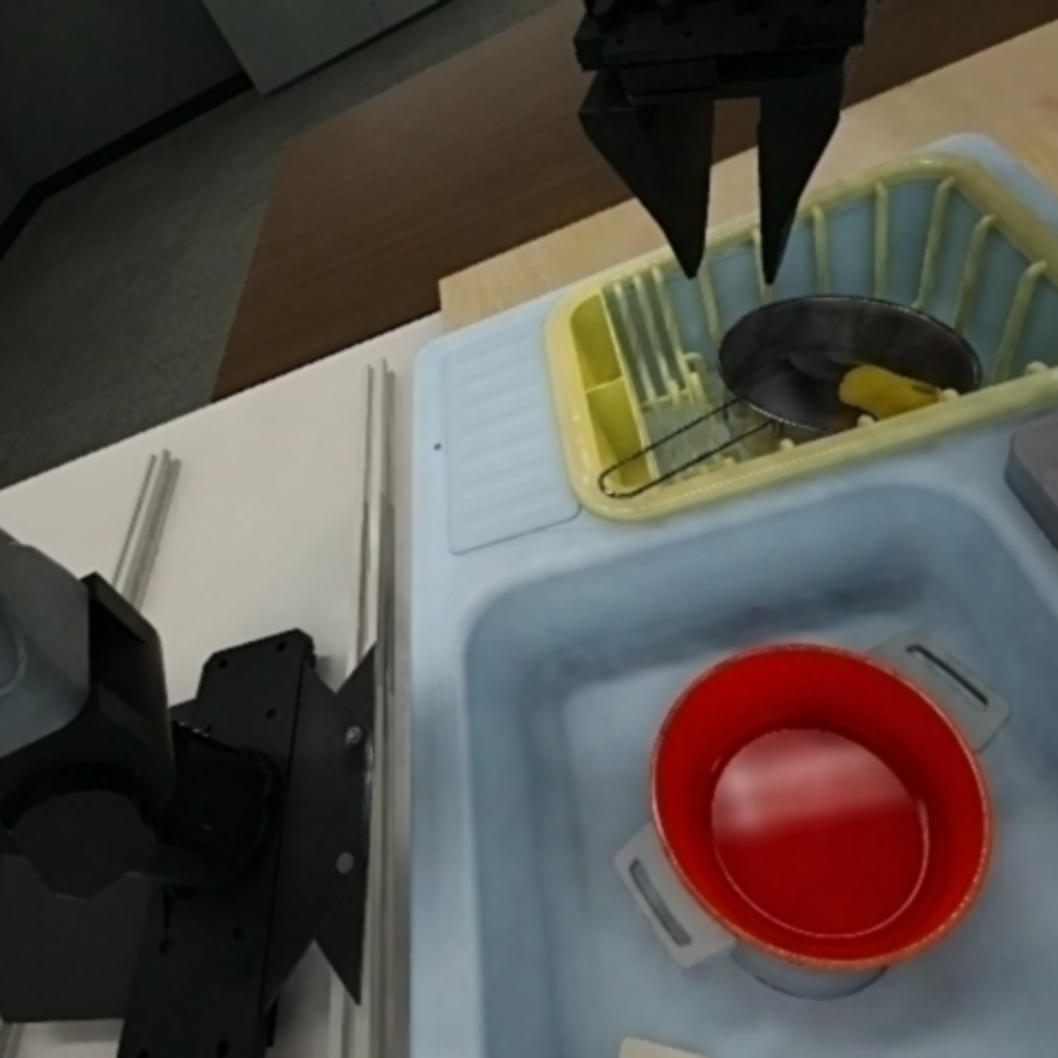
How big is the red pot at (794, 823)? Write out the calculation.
True size ≈ 9.5 cm
Opposite edges: (812, 643), (812, 964)
Size in pixels = 964 − 643 = 321 px
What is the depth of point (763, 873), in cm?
22.4
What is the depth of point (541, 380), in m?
0.309
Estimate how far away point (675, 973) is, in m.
0.220
